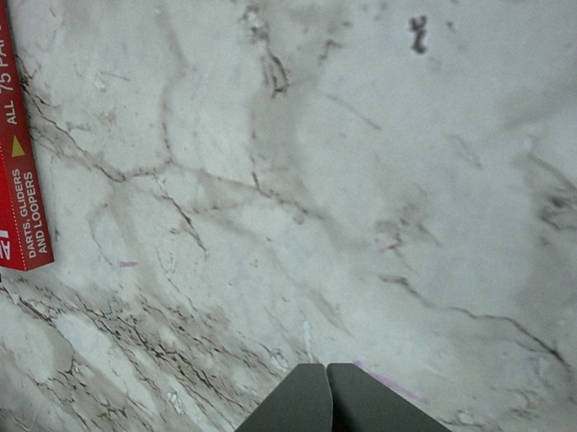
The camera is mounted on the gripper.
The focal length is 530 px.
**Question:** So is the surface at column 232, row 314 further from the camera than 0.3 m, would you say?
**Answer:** No

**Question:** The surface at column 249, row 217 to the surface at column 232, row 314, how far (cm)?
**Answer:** About 4.1 cm apart.

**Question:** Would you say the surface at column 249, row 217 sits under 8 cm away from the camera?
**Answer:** No

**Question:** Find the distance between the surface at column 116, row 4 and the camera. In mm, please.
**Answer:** 198 mm from the camera.

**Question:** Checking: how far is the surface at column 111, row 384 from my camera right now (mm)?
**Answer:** Depth: 262 mm.

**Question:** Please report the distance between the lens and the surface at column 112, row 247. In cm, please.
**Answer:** 23.5 cm, roughly.

